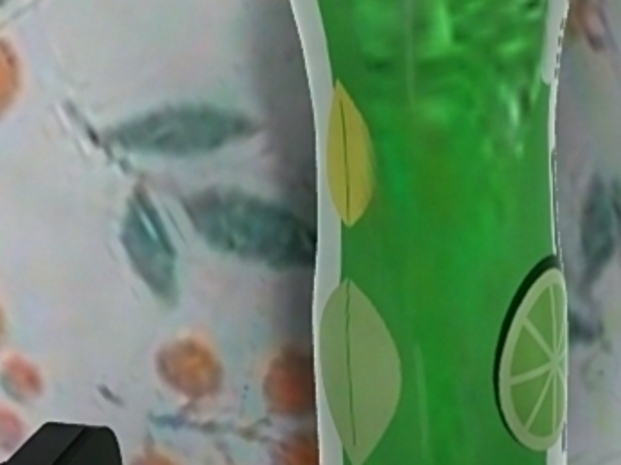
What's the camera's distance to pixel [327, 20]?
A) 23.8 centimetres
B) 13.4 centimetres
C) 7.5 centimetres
B
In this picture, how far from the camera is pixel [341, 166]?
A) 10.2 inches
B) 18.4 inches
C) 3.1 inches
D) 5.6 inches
D
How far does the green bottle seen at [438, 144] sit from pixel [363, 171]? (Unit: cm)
1.6 centimetres
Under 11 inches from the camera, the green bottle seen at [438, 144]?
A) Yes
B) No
A
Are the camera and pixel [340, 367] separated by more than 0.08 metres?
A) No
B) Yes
B
